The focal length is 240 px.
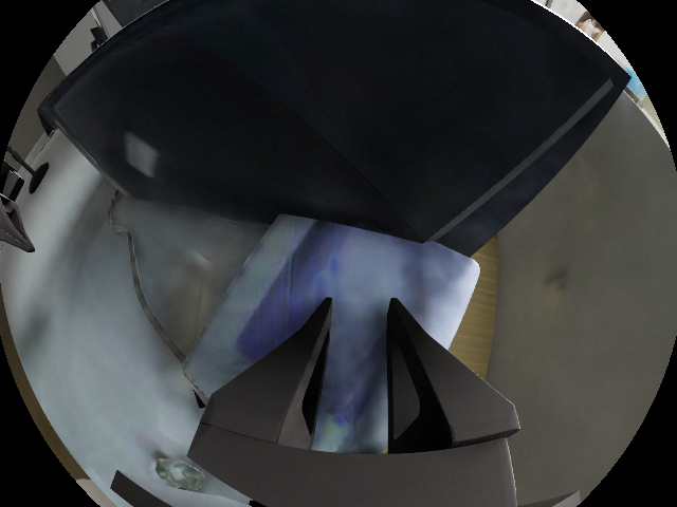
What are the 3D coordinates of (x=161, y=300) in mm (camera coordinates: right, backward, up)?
(-144, -155, -38)

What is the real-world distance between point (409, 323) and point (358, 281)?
44mm

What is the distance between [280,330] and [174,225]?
153 millimetres

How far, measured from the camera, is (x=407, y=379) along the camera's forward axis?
8.8cm

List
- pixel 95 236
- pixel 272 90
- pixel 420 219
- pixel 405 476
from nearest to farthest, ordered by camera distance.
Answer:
pixel 405 476, pixel 272 90, pixel 420 219, pixel 95 236

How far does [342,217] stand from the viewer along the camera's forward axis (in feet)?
0.411

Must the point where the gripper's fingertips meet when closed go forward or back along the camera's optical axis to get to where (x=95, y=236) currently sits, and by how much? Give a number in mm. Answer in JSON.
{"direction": "forward", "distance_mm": 69}

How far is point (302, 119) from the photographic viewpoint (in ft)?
0.237

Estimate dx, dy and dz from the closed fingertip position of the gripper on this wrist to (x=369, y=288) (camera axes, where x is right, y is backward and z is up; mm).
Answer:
(5, -5, 8)

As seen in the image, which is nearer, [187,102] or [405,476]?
[405,476]

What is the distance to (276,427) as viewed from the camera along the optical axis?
38mm

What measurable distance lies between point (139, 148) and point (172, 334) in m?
0.133

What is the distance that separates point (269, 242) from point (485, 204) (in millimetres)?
112

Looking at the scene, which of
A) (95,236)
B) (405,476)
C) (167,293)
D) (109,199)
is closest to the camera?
(405,476)

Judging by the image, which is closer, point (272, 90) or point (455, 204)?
point (272, 90)

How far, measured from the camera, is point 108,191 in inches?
8.22

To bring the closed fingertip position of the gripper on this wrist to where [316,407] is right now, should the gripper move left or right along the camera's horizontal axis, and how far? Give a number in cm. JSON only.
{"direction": "left", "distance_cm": 2.0}

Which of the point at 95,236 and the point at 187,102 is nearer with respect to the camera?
the point at 187,102

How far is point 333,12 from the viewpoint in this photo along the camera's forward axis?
0.036 metres

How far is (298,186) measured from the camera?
10.9cm

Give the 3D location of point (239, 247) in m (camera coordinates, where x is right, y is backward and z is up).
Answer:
(-0.075, -0.171, 0.004)

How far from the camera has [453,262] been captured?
0.404 ft

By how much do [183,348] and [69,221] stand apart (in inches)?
12.93

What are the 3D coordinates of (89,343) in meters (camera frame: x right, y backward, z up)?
(-0.252, -0.135, -0.092)

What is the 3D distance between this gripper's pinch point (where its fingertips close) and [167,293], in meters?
0.155

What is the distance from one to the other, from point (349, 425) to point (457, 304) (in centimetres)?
8.2

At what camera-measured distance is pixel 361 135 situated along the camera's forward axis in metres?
0.073
